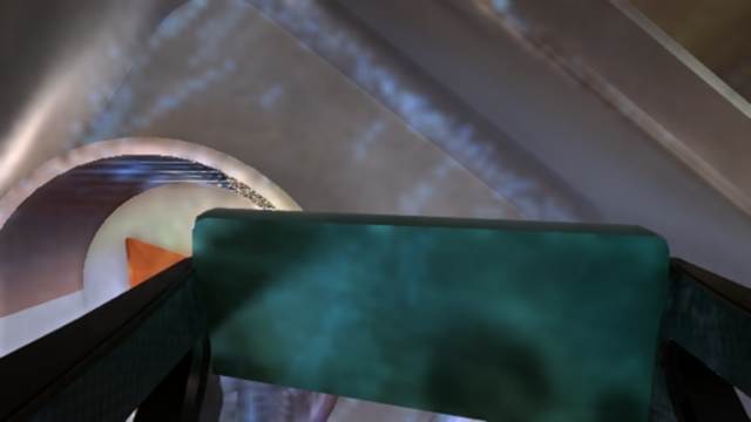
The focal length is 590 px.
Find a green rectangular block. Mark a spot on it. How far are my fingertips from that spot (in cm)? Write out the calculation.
Where the fingertips would meet: at (426, 295), depth ≈ 8.9 cm
Green rectangular block: at (339, 326), depth ≈ 8.3 cm
Ahead = object depth - fingertip depth = 8.3 - 8.9 = -0.6 cm
Right of the fingertips ≈ -1.3 cm
Down from the fingertips ≈ 0.4 cm
Total distance = √(ahead² + right² + down²) = √((-0.6)² + (-1.3)² + 0.4²) = 1.5 cm
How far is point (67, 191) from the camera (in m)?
0.299
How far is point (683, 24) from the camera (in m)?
0.307
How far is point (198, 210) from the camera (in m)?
0.344
